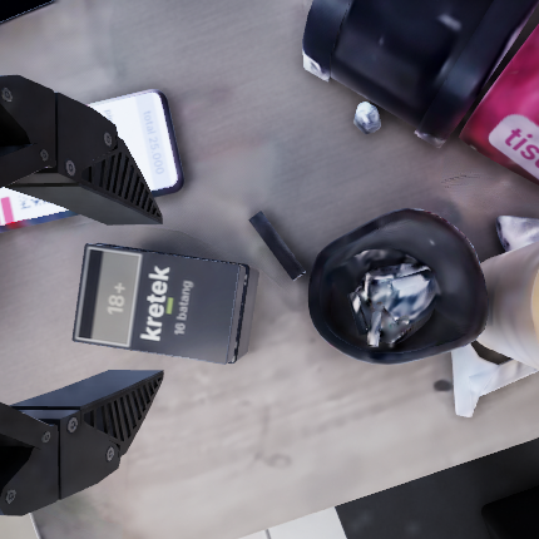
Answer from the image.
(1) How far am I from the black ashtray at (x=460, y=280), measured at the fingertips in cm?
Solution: 16.8 cm
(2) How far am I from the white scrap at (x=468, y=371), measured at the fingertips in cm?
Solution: 20.3 cm
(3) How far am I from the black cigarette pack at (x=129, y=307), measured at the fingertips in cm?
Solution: 2.5 cm
